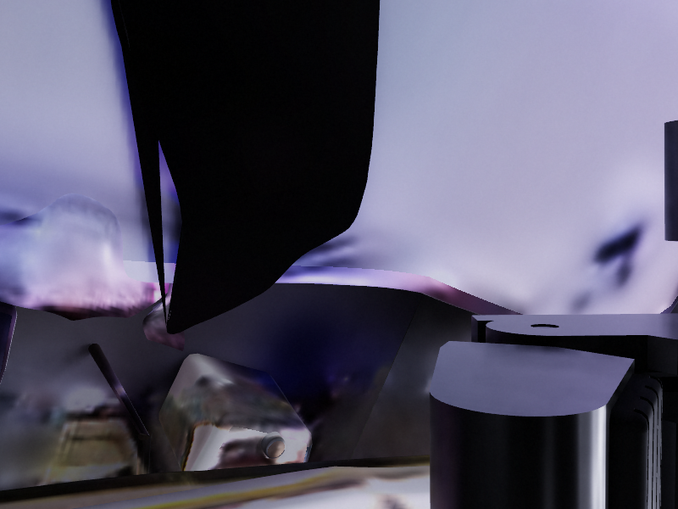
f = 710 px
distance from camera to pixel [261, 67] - 11 in
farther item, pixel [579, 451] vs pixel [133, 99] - pixel [133, 99]
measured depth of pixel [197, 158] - 12 in
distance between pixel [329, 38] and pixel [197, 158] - 3 in
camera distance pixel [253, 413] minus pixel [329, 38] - 35 in
